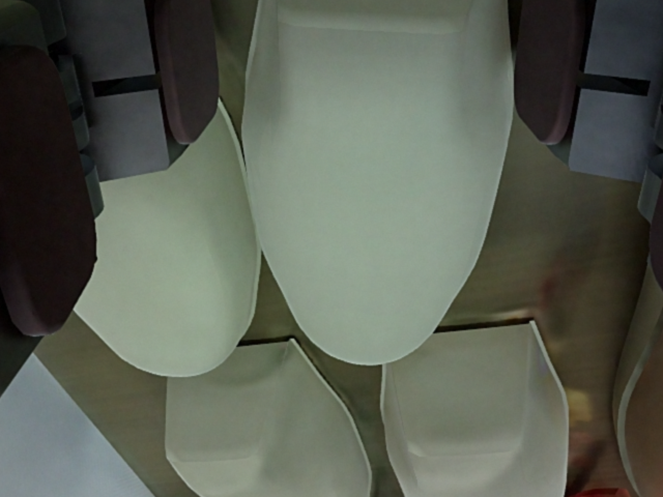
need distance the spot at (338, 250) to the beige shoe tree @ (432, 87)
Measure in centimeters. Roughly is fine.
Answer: 5 cm.
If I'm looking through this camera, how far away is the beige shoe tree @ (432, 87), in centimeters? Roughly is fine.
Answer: 13 cm.
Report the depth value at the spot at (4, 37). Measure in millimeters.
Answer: 67 mm.
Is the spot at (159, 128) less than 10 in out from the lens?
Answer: Yes.
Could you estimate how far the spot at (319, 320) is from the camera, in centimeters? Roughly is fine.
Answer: 20 cm.
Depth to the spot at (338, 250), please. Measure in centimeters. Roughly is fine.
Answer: 17 cm.
